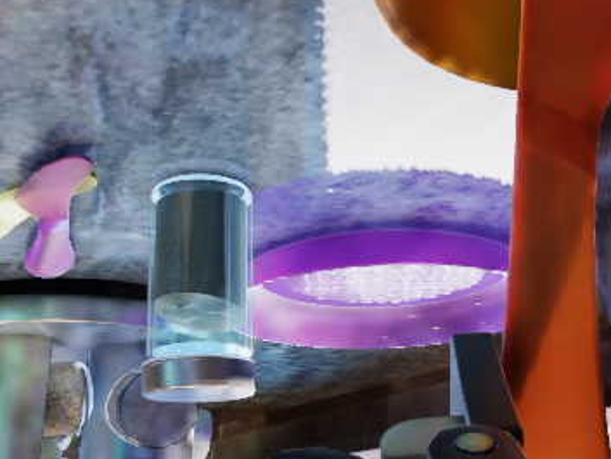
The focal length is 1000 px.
Is the separation between the purple plastic knife at column 42, row 257 and the camera under 34 centimeters? Reply YES or NO.
NO.
Which is at less depth: the spot at column 578, row 421 or the spot at column 395, row 295? Use a full sentence.
Between the spot at column 578, row 421 and the spot at column 395, row 295, the lens is nearest to the spot at column 578, row 421.
Please report how much more distance separates the camera from the spot at column 241, row 373 than from the spot at column 331, row 77. Use a full sentence.
Behind the spot at column 331, row 77, at a greater camera distance, sits the spot at column 241, row 373, by 5.6 centimeters.
checking depth order, the spot at column 418, row 28 or the spot at column 14, row 267 nearer the camera? Use a full sentence.
Between the spot at column 418, row 28 and the spot at column 14, row 267, the one more in the foreground is the spot at column 418, row 28.
Quick check: how far is the purple plastic knife at column 42, row 257 from the spot at column 14, row 267? Use a full sentence.
A string stretched from the purple plastic knife at column 42, row 257 to the spot at column 14, row 267 would measure 5.7 centimeters.
I need to know: is the spot at column 303, row 404 over 200 centimeters from the camera? Reply YES or NO.
NO.
How far off is the spot at column 395, row 295 from the spot at column 303, row 404? Use a full sentence.
The segment joining the spot at column 303, row 404 and the spot at column 395, row 295 has a length of 41.5 centimeters.
What's the 3D distance the spot at column 418, row 28 to the spot at column 331, row 77? Use a full sentence.
In the real scene, the spot at column 418, row 28 and the spot at column 331, row 77 are separated by 19.3 centimeters, point to point.
